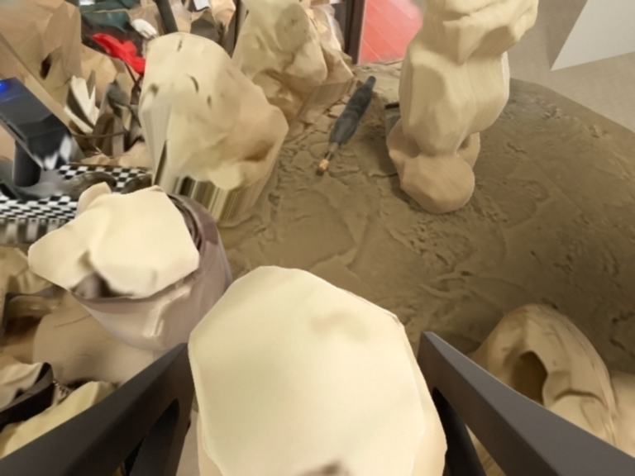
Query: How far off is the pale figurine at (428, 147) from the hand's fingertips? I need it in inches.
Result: 9.3
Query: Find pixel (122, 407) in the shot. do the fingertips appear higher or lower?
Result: higher
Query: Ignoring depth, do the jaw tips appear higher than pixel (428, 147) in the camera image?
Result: no
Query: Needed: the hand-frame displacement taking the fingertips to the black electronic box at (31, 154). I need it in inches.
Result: left by 7.6, then up by 0.4, then forward by 7.2
